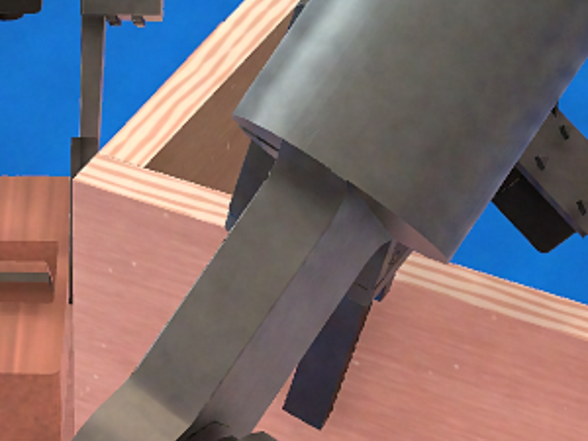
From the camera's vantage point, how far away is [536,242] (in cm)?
110.5

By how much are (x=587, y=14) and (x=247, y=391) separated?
11.4 cm

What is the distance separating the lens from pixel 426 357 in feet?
3.77

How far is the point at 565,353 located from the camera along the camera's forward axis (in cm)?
112.6

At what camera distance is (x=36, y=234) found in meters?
1.37

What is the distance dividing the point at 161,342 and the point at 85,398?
0.29 meters

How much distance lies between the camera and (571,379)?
44.46 inches

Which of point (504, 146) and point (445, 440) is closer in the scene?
point (504, 146)

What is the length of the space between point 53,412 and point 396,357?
7.82 inches

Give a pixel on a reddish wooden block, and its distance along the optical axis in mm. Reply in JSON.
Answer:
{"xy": [24, 296], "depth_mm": 1364}

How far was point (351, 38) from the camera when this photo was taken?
928mm

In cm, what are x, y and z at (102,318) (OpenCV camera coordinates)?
(-5.5, 2.8, 119.8)

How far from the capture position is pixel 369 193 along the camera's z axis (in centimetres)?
92.2

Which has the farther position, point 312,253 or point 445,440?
point 445,440

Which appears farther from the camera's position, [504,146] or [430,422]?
[430,422]

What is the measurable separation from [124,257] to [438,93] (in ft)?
0.89

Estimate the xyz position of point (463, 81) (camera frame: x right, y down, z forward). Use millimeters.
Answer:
(37, -31, 925)

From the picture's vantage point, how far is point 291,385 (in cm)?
116.8
